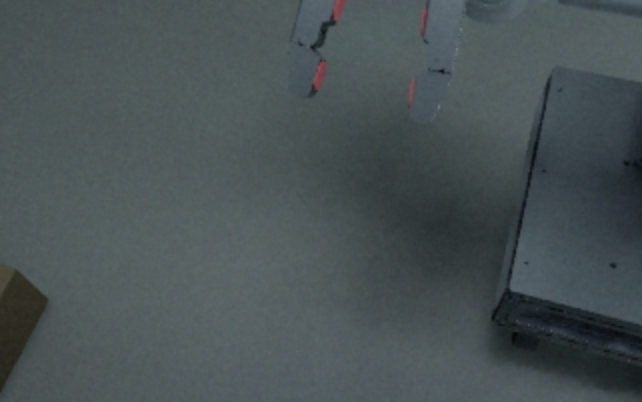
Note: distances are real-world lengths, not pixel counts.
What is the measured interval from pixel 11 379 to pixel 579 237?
1289 mm

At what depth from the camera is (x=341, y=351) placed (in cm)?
161.9

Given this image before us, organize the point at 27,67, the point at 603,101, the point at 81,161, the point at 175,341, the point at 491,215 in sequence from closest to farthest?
the point at 603,101 → the point at 175,341 → the point at 491,215 → the point at 81,161 → the point at 27,67

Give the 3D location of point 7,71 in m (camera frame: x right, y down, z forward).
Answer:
(-0.948, -0.392, 2.070)

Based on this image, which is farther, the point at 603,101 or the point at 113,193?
the point at 113,193

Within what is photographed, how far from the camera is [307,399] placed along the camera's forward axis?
5.145 ft

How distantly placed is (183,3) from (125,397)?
121.9 cm

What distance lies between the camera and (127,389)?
1.592 meters

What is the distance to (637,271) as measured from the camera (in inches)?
49.08

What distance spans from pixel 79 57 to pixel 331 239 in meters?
0.979

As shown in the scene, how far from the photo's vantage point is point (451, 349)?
1613 mm

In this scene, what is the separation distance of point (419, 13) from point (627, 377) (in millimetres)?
1152

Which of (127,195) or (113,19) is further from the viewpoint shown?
(113,19)

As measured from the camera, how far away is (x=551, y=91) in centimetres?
143.9

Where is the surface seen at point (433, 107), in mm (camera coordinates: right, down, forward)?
(113, -95, 718)

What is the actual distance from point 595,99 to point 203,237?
3.152 feet

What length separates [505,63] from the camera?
200.3 cm

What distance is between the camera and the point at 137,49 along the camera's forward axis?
2.089 meters

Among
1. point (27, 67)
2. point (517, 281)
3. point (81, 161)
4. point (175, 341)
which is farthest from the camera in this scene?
point (27, 67)

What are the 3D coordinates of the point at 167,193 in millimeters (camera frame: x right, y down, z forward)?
(-410, -21, 1842)

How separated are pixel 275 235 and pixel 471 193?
1.675 ft

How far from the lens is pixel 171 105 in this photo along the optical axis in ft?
6.502

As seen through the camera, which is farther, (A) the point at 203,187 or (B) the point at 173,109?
(B) the point at 173,109
